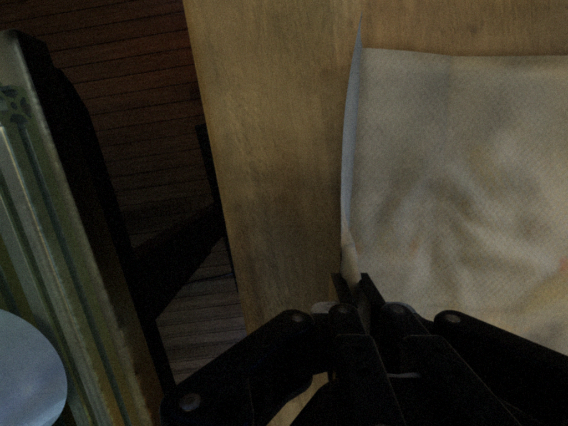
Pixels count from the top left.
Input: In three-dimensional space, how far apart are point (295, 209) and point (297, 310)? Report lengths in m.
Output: ~0.141 m
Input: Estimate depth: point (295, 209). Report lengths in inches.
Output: ~9.9 in
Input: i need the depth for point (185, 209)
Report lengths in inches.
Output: ~46.1 in
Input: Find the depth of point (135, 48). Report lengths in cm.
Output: ~106.7 cm
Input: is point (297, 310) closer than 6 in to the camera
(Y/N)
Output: Y
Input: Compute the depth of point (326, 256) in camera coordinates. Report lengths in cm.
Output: ~26.0 cm
